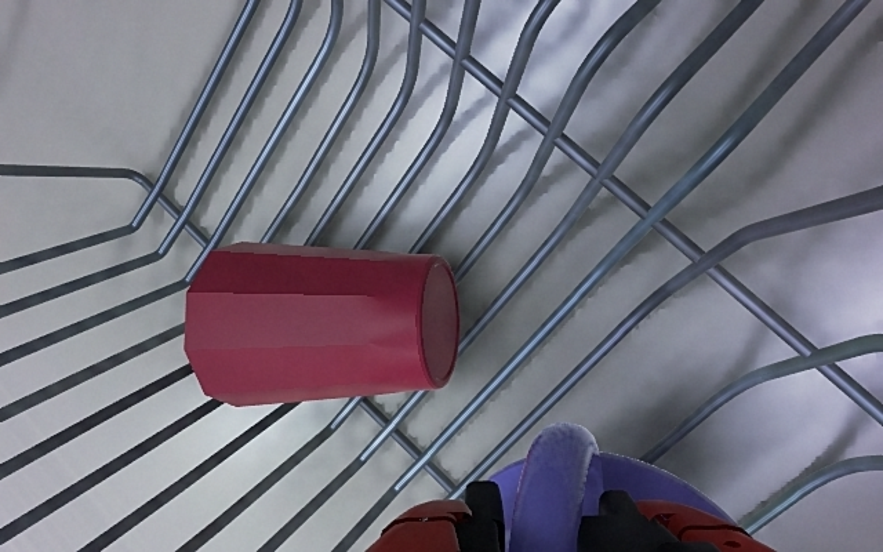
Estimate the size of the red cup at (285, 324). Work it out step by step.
Physical span ≈ 6.3 cm
Edges: (184, 324), (459, 324)
Apparent span = 459 - 184 = 275 px
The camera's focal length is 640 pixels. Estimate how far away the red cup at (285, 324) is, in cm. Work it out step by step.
Depth = focal length × physical span / apparent span = 640 × 6.3 / 275 = 14.7 cm
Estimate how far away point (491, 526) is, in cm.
7.3
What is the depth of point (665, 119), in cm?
13.8
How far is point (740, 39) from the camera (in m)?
0.13
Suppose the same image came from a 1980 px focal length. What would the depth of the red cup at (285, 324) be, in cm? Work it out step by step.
Depth = focal length × physical span / apparent span = 1980 × 6.3 / 275 = 45.4 cm
